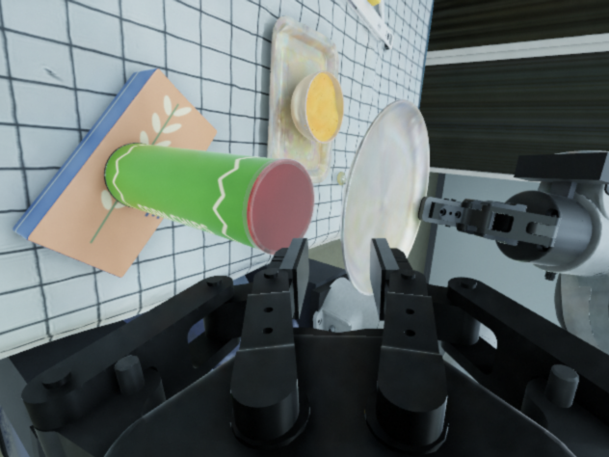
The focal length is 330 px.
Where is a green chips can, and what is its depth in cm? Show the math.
Location: (149, 174)
Edge pixels: (176, 221), (192, 149)
Size in pixels = sqrt((192 - 176)^2 + (221 - 149)^2) = 74 px
Physical size ≈ 6.0 cm
Depth = focal length * physical size / size in pixels = 330 * 6.0 / 74 = 26.8 cm
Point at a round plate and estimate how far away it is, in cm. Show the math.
Location: (385, 185)
Edge pixels: (362, 293), (406, 100)
Size in pixels = sqrt((406 - 362)^2 + (293 - 100)^2) = 198 px
Physical size ≈ 13.6 cm
Depth = focal length * physical size / size in pixels = 330 * 13.6 / 198 = 22.7 cm
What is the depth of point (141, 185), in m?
0.273
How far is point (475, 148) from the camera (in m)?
1.406
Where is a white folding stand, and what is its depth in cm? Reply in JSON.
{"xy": [381, 28], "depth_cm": 73.3}
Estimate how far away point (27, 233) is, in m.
0.276
